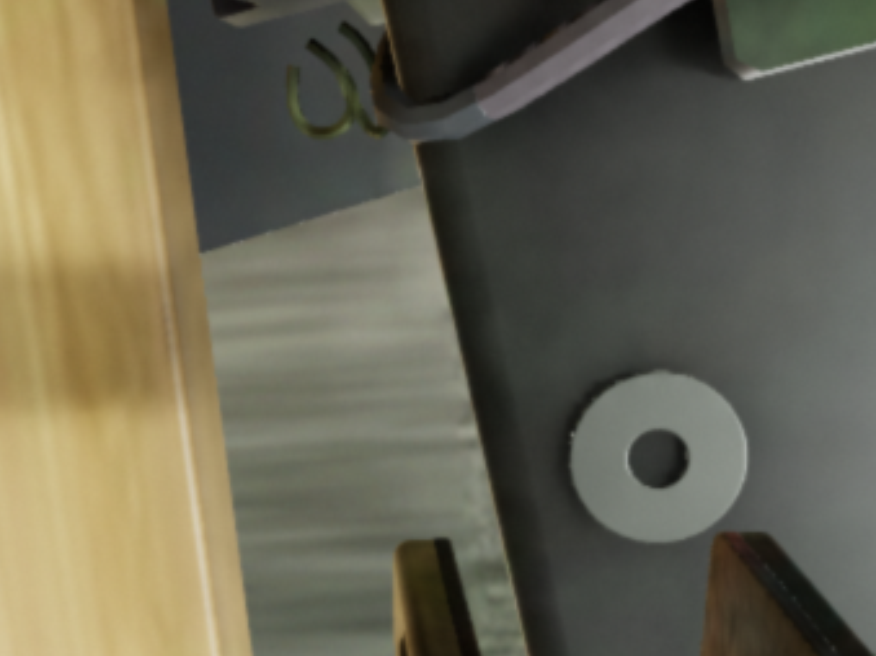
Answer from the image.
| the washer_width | 1.0 in |
